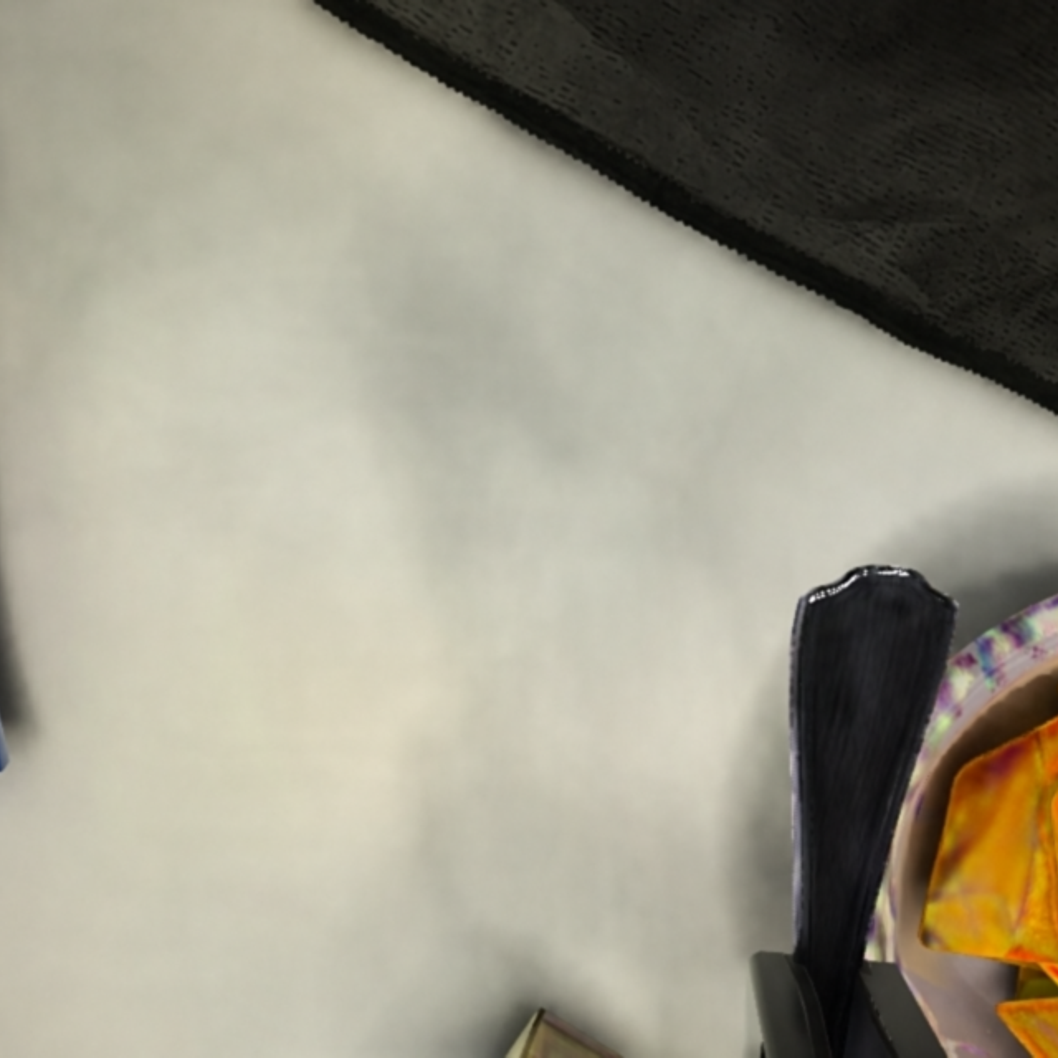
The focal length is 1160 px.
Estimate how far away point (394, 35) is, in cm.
24.8
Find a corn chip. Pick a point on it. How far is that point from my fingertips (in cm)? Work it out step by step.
Where the fingertips would meet: pixel (816, 1024), depth ≈ 15.9 cm
Corn chip: pixel (979, 885), depth ≈ 25.7 cm
Ahead = object depth − fingertip depth = 25.7 − 15.9 = 9.8 cm
Right of the fingertips ≈ 5.0 cm
Down from the fingertips ≈ 1.1 cm
Distance = √(ahead² + right² + down²) = √(9.8² + 5.0² + 1.1²) = 11.1 cm
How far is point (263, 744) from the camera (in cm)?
27.0
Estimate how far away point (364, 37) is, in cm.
25.2
